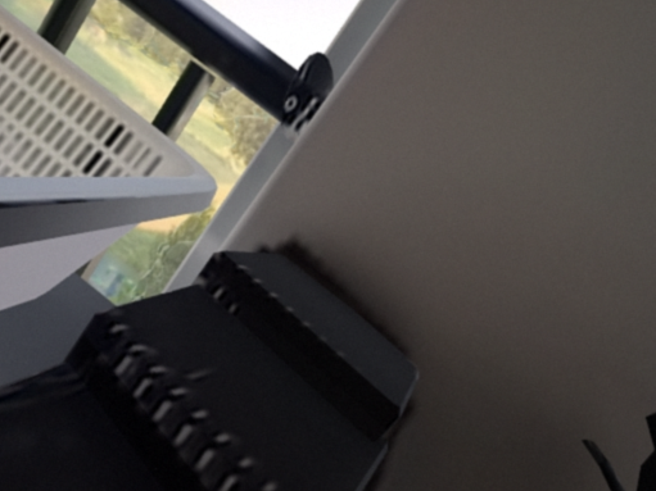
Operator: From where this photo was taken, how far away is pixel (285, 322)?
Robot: 267 mm
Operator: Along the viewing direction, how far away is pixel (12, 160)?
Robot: 349 mm
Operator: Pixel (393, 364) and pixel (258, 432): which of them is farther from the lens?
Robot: Pixel (393, 364)
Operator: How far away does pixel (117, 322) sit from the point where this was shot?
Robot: 199 mm
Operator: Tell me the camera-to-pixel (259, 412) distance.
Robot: 212 mm
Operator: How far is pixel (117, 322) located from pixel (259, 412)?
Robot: 69 mm
